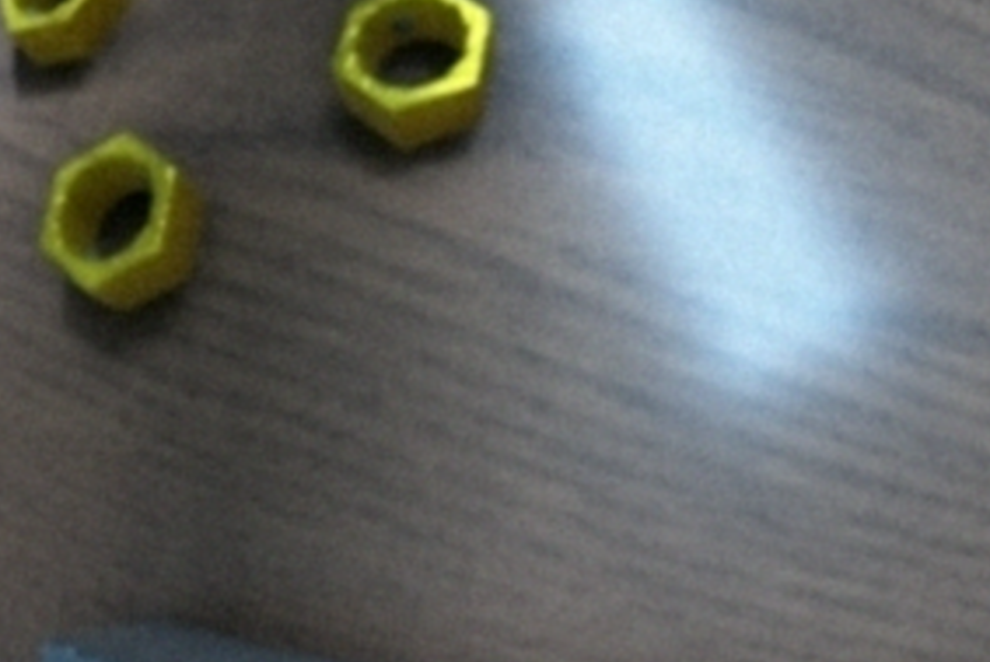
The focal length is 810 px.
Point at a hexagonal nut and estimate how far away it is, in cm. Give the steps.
Location: (421, 15)
Opposite edges: (339, 89), (493, 37)
Size in the image = sqrt((493 - 339)^2 + (89 - 37)^2) = 163 px
Physical size ≈ 3.2 cm
Distance from the camera = focal length * physical size / size in the image = 810 * 3.2 / 163 = 15.9 cm
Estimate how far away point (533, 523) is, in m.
0.14
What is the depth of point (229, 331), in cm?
15.2
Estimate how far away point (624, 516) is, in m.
0.14
